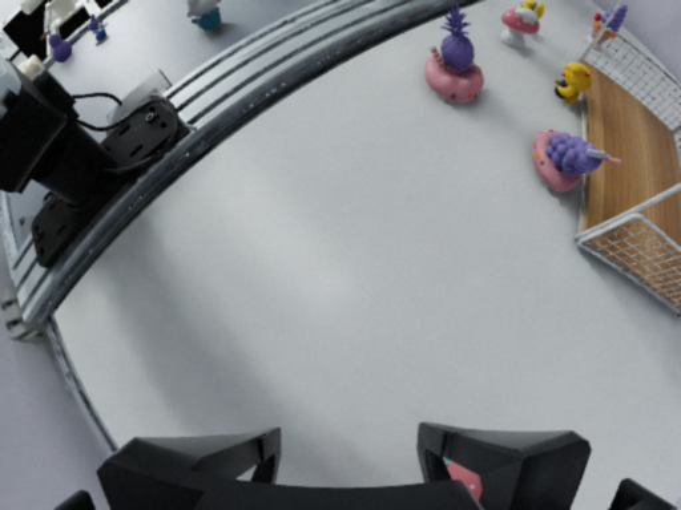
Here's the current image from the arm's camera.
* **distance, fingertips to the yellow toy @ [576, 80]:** 38 cm.
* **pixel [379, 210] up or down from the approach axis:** Up.
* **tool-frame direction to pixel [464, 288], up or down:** Up.
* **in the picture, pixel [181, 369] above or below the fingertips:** Above.
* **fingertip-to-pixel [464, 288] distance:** 15 cm.
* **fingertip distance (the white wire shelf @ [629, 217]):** 23 cm.
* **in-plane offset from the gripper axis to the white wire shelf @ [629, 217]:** Right 20 cm; up 11 cm.
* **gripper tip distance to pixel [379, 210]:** 17 cm.
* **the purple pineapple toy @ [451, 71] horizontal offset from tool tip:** Right 10 cm.
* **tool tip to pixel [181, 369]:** 16 cm.
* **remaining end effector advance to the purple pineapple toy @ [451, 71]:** 12 cm.
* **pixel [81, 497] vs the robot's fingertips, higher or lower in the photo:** Lower.
